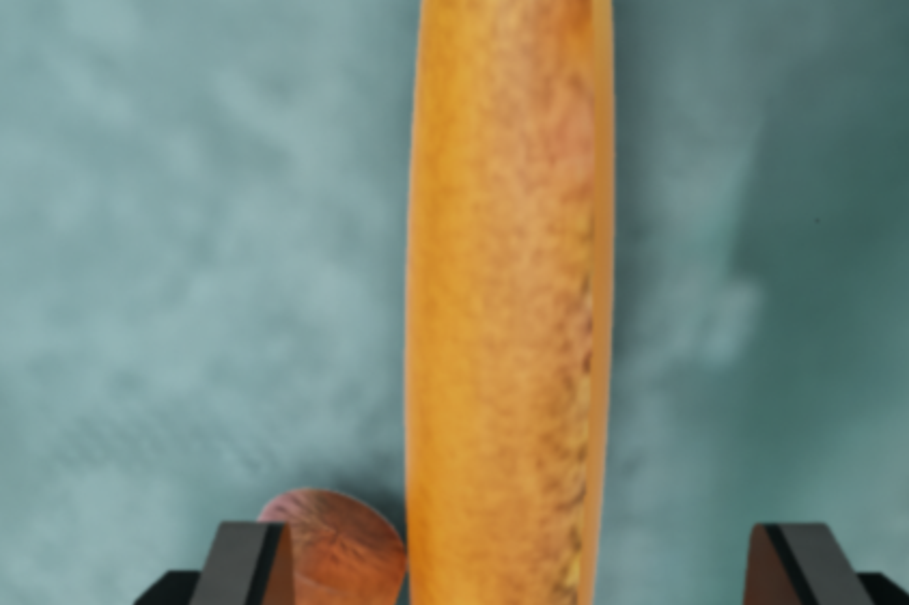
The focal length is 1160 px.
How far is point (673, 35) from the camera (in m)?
0.165
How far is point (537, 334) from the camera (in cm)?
14.9
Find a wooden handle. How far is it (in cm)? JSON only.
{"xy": [546, 65], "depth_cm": 13.7}
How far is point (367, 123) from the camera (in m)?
0.168
